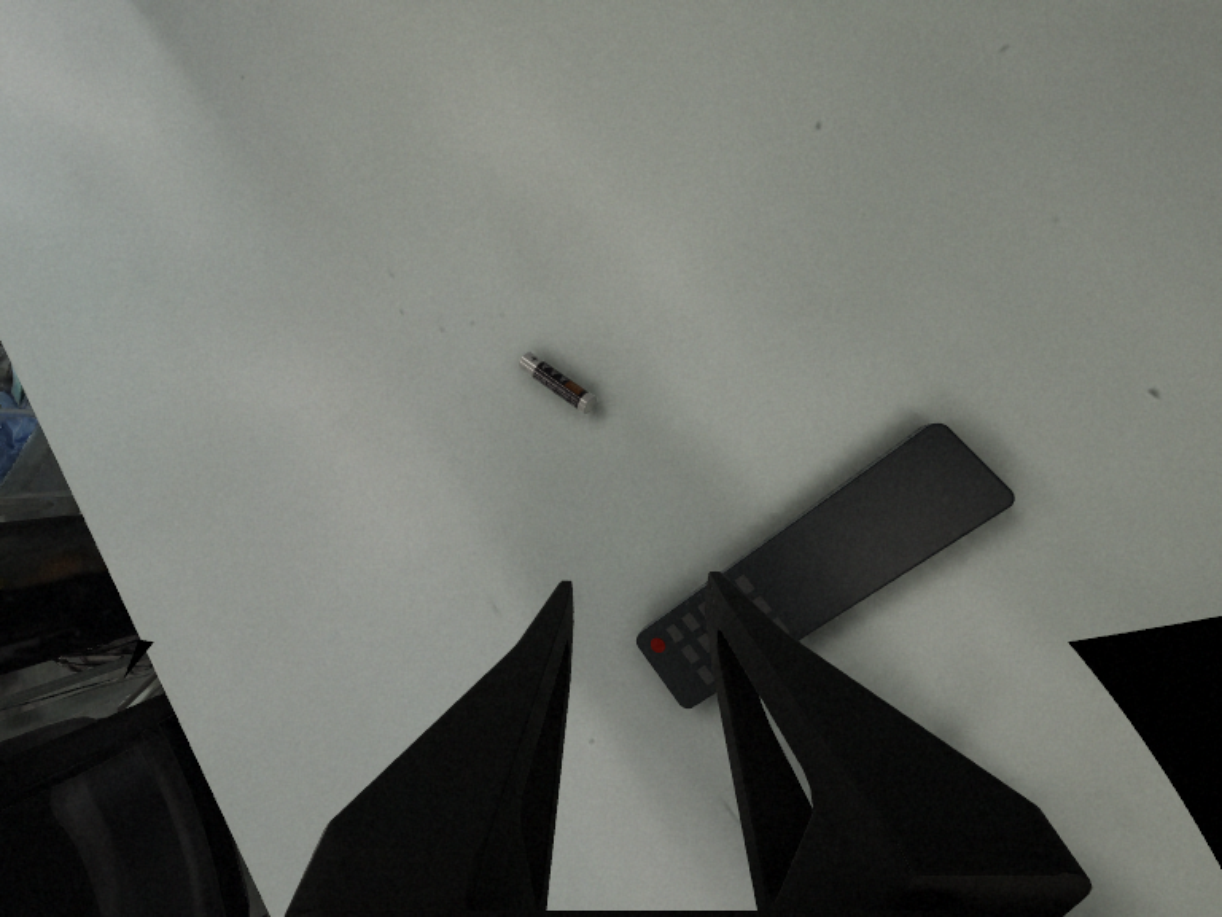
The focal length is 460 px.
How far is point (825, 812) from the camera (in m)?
0.061
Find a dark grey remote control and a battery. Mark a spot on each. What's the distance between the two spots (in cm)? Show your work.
Dark grey remote control: pixel (874, 543), depth ≈ 17.2 cm
Battery: pixel (572, 392), depth ≈ 21.8 cm
Offset in the image plane ≈ 13.4 cm
Depth offset = 21.8 - 17.2 = 4.6 cm
Total distance = √(offset in the image plane² + depth offset²) = √(13.4² + 4.6²) = 14.2 cm
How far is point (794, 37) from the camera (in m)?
0.192
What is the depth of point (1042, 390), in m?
0.165
